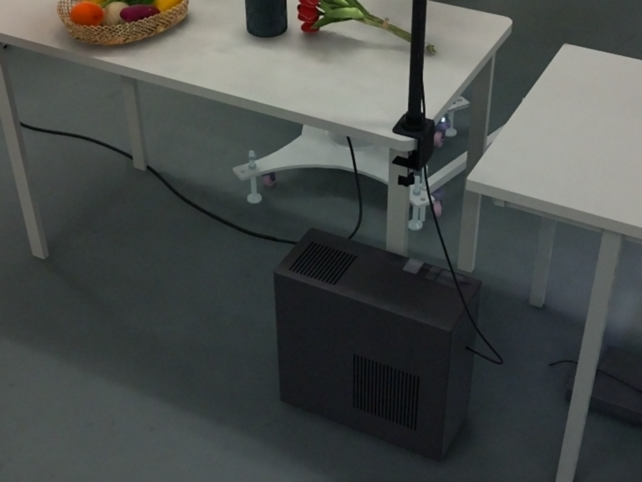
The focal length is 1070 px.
> How far into the scene is the black desk mount @ (405, 129), counting from the camera? Reply in plain English.
Roughly 2.13 metres.
> Along the viewing direction, how far away is the wicker basket @ (174, 16)? Reply in plain English.
About 2.47 metres from the camera.
> Where along the depth axis is the computer @ (386, 366), counting from the camera? Reply in plain English.
Maybe 2.32 metres.
